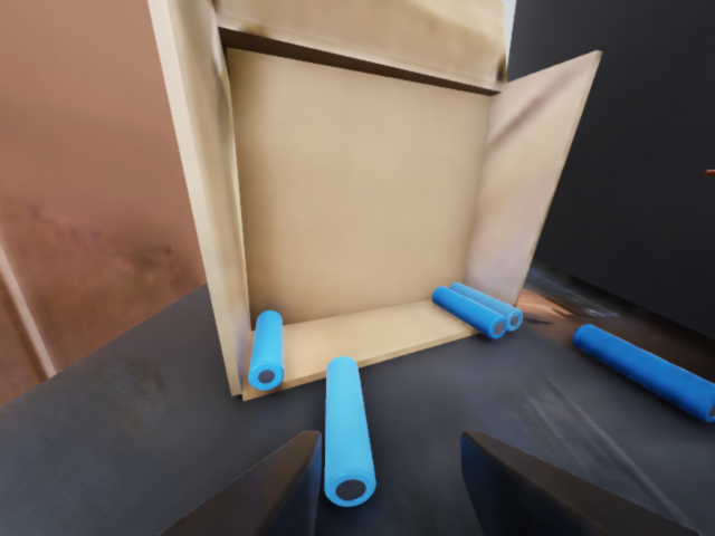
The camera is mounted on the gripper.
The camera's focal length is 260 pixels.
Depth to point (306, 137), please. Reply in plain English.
Measured from the camera, point (306, 137) is 130 millimetres away.
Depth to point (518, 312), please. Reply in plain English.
Measured from the camera, point (518, 312) is 147 millimetres away.
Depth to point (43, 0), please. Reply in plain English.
Measured from the camera, point (43, 0) is 290 millimetres away.
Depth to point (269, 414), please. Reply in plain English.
Measured from the camera, point (269, 414) is 103 millimetres away.
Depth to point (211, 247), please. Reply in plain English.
Measured from the camera, point (211, 247) is 83 millimetres away.
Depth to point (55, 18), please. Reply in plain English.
Measured from the camera, point (55, 18) is 302 millimetres away.
